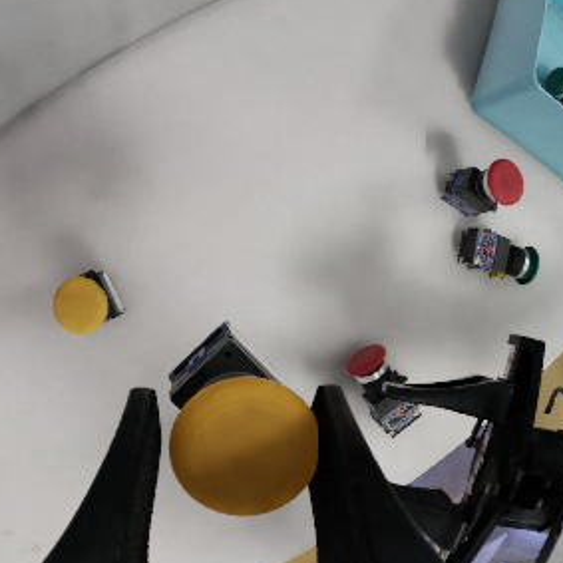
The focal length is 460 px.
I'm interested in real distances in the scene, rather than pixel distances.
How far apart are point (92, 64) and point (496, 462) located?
41.6 cm

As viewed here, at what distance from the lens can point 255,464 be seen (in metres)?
0.104

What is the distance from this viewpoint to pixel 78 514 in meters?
0.076

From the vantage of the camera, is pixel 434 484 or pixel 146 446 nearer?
pixel 146 446

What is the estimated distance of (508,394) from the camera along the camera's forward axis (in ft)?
0.757

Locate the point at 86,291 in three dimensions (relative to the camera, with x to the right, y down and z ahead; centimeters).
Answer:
(-12.5, 0.6, 27.5)

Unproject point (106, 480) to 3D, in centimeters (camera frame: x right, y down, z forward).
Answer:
(-3.5, 4.1, 8.3)

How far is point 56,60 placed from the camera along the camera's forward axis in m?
0.279

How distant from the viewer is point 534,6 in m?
0.331

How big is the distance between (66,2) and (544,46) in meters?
0.491

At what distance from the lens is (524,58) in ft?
1.074

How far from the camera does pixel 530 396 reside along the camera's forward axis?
238 mm

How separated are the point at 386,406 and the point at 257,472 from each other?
286 millimetres

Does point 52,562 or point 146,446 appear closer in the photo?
point 52,562

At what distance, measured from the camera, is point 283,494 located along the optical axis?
106 mm

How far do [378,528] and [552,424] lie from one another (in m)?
1.583

